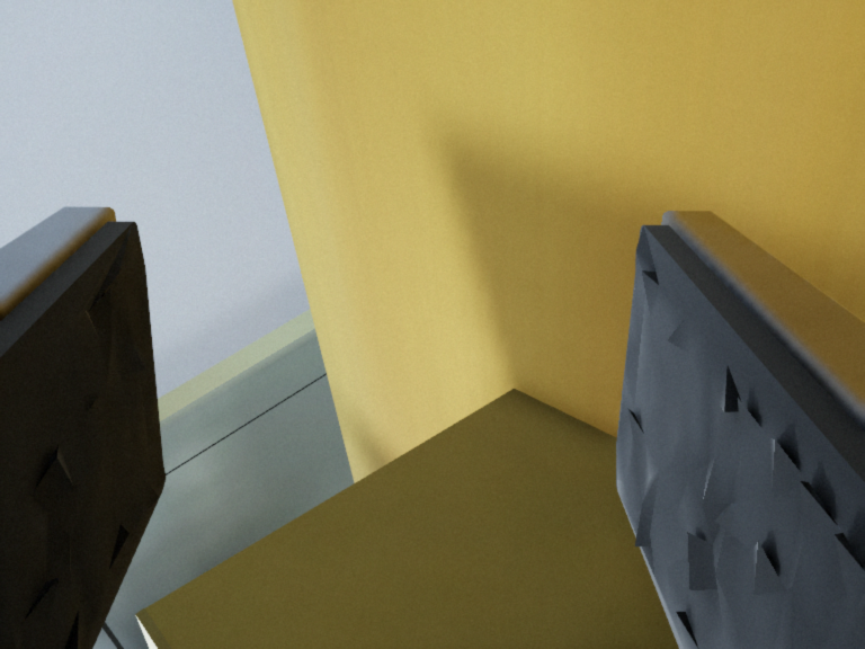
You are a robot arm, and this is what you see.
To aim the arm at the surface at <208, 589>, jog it 4.2 cm left and 9.6 cm down.
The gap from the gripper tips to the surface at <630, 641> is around 10.6 cm.
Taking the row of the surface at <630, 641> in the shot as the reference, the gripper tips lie above it.
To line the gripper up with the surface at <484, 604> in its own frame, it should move 1.5 cm right and 8.4 cm down.
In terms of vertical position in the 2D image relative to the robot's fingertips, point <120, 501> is further down.
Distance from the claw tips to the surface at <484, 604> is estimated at 11.4 cm.
